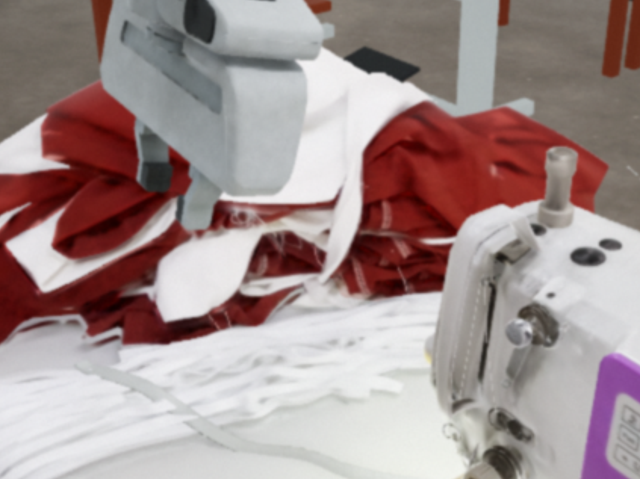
From where this photo was taken, how far away is point [580, 451]? About 508 millimetres.
From where this photo was taken, how far away is point [53, 222]? About 858 millimetres.
From where this photo was taken, how far away is point [330, 219]? About 892 millimetres.
